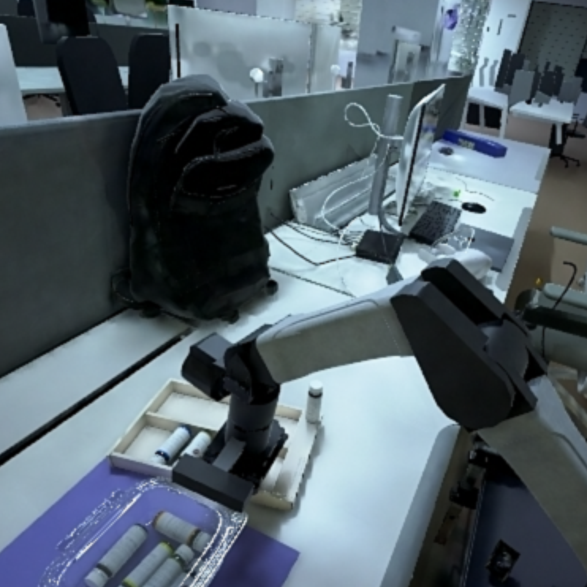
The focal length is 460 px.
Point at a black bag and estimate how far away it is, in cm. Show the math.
Position in the image: (181, 266)
Opposite edges: (192, 317), (206, 74)
Apparent span = √((206 − 192)² + (317 − 74)²) = 243 px
Actual span ≈ 51.6 cm
Distance from the camera = focal length × actual span ÷ apparent span = 460 × 51.6 ÷ 243 = 97.7 cm
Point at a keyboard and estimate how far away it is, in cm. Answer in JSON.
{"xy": [426, 228], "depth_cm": 166.2}
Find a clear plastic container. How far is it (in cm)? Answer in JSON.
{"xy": [177, 545], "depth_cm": 53.2}
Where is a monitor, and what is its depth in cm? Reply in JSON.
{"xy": [410, 159], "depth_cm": 135.8}
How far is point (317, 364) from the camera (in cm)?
44.9
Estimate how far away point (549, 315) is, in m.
0.70
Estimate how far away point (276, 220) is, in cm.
153.3
